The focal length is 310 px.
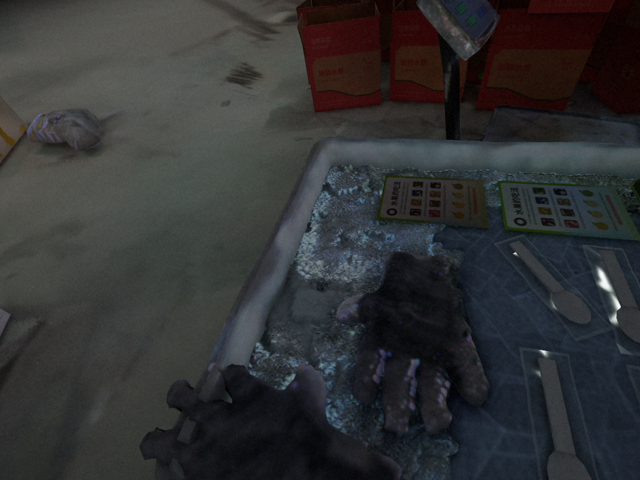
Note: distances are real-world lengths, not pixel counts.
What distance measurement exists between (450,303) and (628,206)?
0.270m

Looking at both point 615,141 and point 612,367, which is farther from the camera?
point 615,141

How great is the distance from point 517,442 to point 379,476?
0.107 m

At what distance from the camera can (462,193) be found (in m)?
0.384

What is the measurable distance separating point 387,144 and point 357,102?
802mm

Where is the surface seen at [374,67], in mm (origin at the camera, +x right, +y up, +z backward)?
(190, 595, -1047)

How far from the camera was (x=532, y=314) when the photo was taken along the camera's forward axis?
0.272 metres

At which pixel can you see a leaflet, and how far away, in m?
(534,203), 0.355 m

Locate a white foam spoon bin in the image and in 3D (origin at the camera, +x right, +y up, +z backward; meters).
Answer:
(438, 158), at (0.169, 0.115, -0.426)

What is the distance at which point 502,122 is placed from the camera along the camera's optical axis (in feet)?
2.573

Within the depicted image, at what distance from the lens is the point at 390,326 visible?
0.860 ft

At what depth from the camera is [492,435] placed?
0.219 meters

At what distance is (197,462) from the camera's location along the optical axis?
20.7cm

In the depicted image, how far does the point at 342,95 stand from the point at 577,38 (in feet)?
2.263

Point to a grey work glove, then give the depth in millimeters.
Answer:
(418,336), 251 millimeters

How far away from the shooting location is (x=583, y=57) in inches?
31.92

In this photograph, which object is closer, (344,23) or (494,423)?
(494,423)

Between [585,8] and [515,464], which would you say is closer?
[515,464]

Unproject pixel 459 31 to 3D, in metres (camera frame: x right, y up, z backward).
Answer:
(0.266, 0.395, -0.568)

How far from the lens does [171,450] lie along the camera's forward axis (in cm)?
21.8
